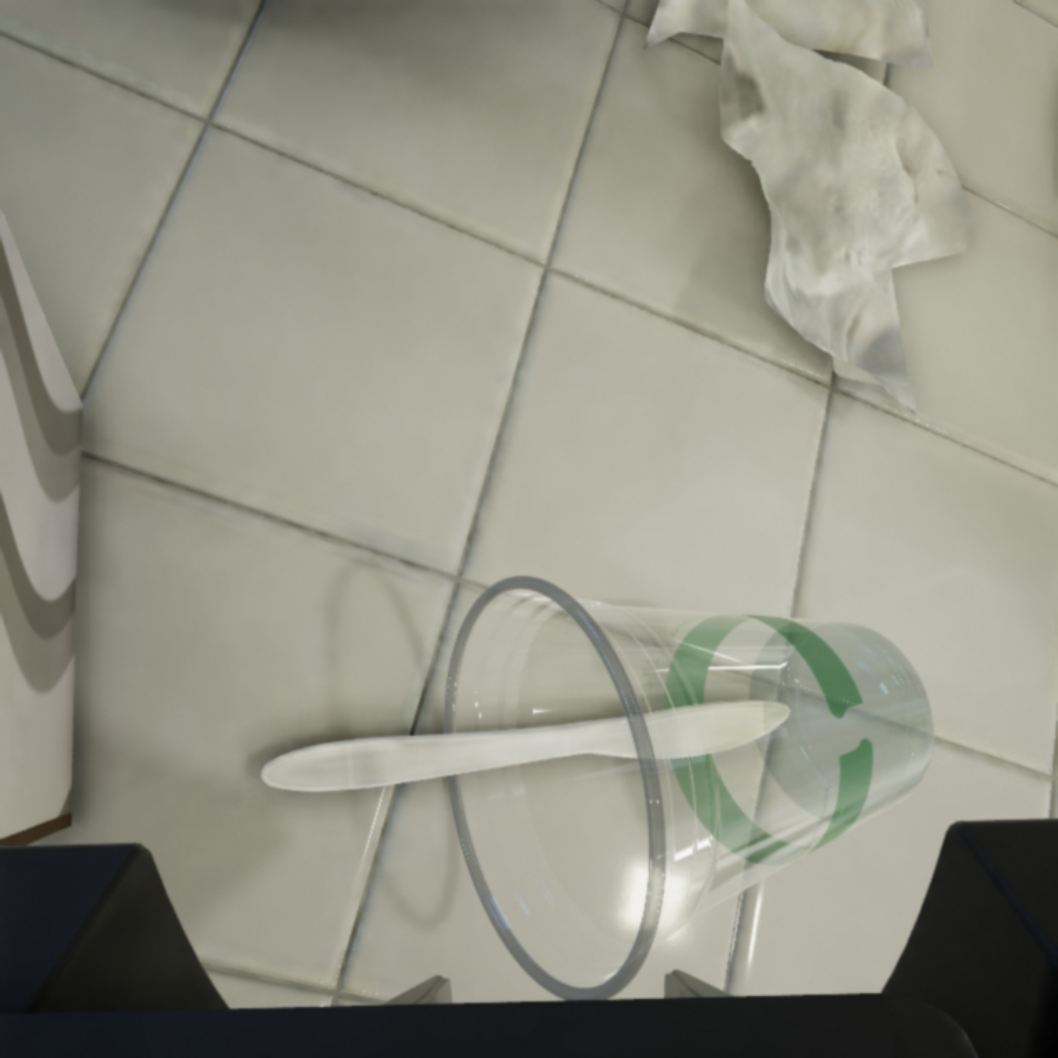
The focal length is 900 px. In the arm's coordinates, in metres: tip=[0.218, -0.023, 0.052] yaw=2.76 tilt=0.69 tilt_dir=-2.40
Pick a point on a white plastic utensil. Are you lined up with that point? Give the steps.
White plastic utensil: pixel (436, 751)
Spot straight below the gripper: (430, 897)
Offset right in the image ≈ 0.000 m
Offset up in the image ≈ 0.038 m
Image right, in the arm's axes = (cos(yaw), sin(yaw)) = (cos(2.76), sin(2.76)) = (-0.928, 0.372)
Image up, in the arm's axes = (-sin(yaw), cos(yaw)) = (-0.372, -0.928)
Move = offset right × image right + offset up × image up = 0.000 × (-0.928, 0.372) + 0.038 × (-0.372, -0.928) = (-0.014, -0.035) m
Target = tip + move = (0.218, -0.023) + (-0.014, -0.035) = (0.204, -0.058) m
Distance to move = √((-0.014)² + (-0.035)²) = 0.038 m
Lined up (within 0.02 m)? 0.038 ≥ 0.02, so no
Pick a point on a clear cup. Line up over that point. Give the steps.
Clear cup: pixel (638, 836)
Spot straight below the gripper: (430, 897)
Offset right in the image ≈ 0.056 m
Offset up in the image ≈ 0.013 m
Image right, in the arm's axes = (cos(yaw), sin(yaw)) = (cos(2.76), sin(2.76)) = (-0.928, 0.372)
Image up, in the arm's axes = (-sin(yaw), cos(yaw)) = (-0.372, -0.928)
Move = offset right × image right + offset up × image up = 0.056 × (-0.928, 0.372) + 0.013 × (-0.372, -0.928) = (-0.057, 0.009) m
Target = tip + move = (0.218, -0.023) + (-0.057, 0.009) = (0.161, -0.014) m
Distance to move = √((-0.057)² + 0.009²) = 0.058 m
Lined up already (within 0.02 m)? 0.058 ≥ 0.02, so no
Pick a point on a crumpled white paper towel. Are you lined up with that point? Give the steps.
Crumpled white paper towel: pixel (839, 123)
Spot straight below the gripper: (430, 897)
Offset right in the image ≈ 0.154 m
Offset up in the image ≈ 0.260 m
Image right, in the arm's axes = (cos(yaw), sin(yaw)) = (cos(2.76), sin(2.76)) = (-0.928, 0.372)
Image up, in the arm's axes = (-sin(yaw), cos(yaw)) = (-0.372, -0.928)
Move = offset right × image right + offset up × image up = 0.154 × (-0.928, 0.372) + 0.260 × (-0.372, -0.928) = (-0.240, -0.184) m
Target = tip + move = (0.218, -0.023) + (-0.240, -0.184) = (-0.022, -0.207) m
Distance to move = √((-0.240)² + (-0.184)²) = 0.302 m
Lined up (within 0.02 m)? 0.302 ≥ 0.02, so no
